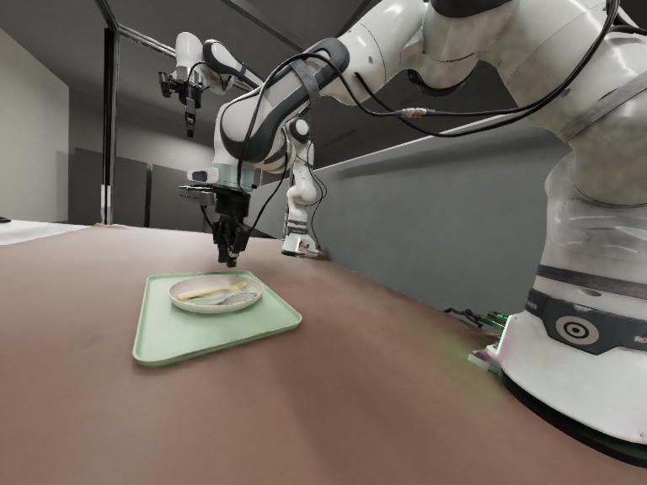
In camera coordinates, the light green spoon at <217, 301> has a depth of 17 inches.
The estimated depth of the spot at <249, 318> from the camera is 16 inches.
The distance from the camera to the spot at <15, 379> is 9 inches.
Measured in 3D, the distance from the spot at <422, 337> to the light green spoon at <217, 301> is 18 inches.
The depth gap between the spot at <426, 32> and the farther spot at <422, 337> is 5 inches.
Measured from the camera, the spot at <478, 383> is 12 inches away.
